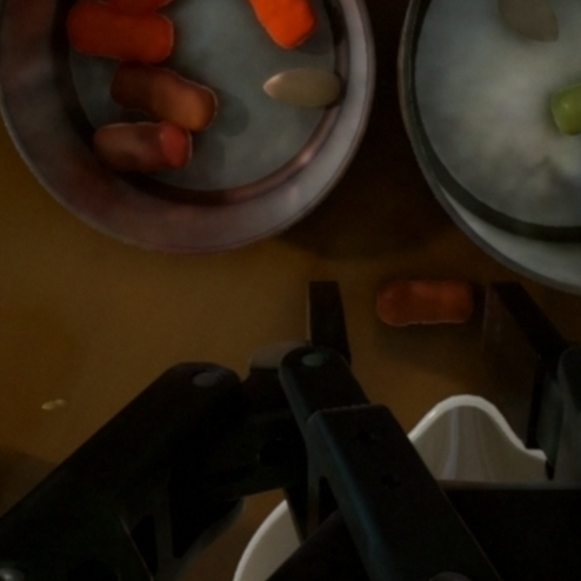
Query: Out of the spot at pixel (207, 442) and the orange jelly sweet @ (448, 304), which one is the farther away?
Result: orange jelly sweet @ (448, 304)
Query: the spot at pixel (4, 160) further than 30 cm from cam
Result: no
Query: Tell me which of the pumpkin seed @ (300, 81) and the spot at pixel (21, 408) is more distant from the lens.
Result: spot at pixel (21, 408)
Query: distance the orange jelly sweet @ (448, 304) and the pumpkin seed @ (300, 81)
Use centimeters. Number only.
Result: 6.5
